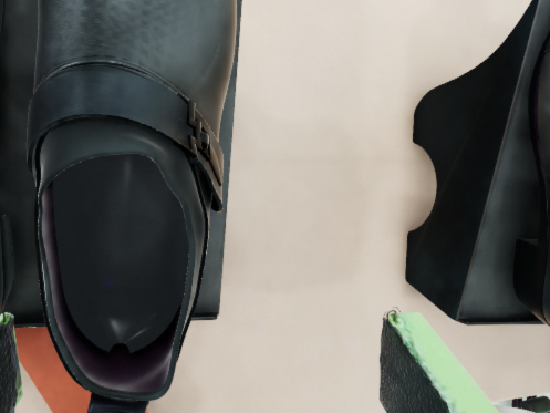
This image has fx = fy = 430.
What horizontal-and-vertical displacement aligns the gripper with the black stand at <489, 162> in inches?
Right: 7.2 inches / up: 0.2 inches
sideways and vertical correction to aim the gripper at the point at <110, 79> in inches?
Left: 1.4 inches / up: 2.4 inches
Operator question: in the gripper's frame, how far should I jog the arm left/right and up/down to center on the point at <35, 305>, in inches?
Left: 4.3 inches / down: 2.8 inches
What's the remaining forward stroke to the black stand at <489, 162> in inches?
7.2 inches
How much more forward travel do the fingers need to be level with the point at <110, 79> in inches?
2.1 inches
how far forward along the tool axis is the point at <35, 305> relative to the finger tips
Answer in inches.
5.1 inches
